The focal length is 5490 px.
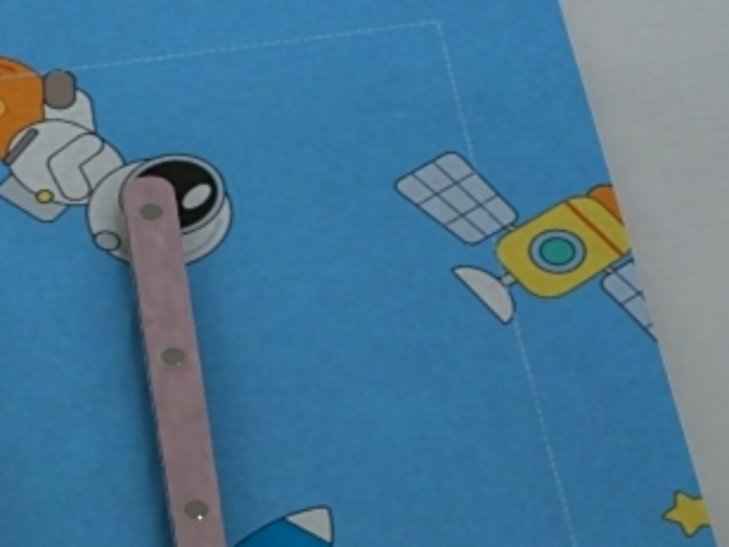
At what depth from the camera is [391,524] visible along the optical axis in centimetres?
126.2

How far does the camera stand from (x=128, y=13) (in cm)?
135.9

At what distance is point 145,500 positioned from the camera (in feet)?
4.147

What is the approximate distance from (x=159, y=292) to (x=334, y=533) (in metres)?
0.076

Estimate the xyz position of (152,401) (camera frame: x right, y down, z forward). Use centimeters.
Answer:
(-4.9, 3.0, 127.5)

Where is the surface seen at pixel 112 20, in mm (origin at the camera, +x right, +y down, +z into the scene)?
(-62, -63, 1358)

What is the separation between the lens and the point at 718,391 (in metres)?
1.293

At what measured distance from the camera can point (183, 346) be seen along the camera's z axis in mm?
1281

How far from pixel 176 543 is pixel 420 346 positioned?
0.290 feet

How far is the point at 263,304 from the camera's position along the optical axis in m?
1.302

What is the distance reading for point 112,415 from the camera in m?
1.279

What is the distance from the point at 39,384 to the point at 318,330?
0.068m

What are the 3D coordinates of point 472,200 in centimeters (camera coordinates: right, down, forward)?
(2.6, -1.8, 132.5)

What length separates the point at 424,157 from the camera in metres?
1.333

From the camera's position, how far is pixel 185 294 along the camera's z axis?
1.292 meters
